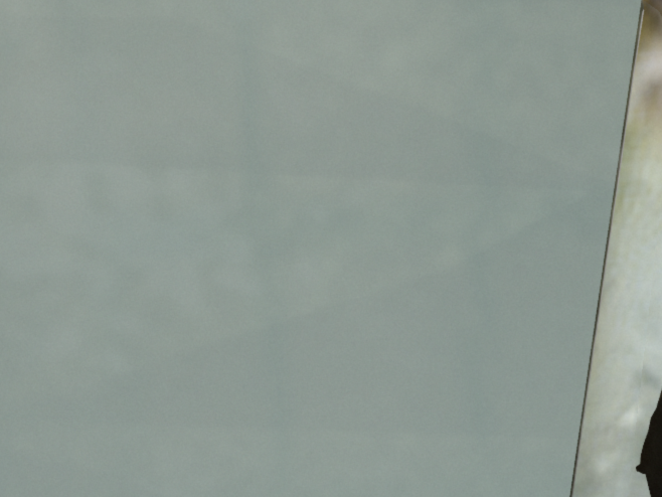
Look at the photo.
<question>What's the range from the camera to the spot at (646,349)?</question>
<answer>4.8 in</answer>
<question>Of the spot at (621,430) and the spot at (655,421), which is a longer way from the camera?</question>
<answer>The spot at (621,430)</answer>
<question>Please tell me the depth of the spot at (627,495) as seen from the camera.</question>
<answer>5.2 in</answer>
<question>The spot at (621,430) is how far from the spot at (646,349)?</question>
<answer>0.6 in</answer>
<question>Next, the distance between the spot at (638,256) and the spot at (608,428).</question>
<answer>1.2 in</answer>
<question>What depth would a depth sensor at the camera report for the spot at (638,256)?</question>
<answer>4.6 in</answer>
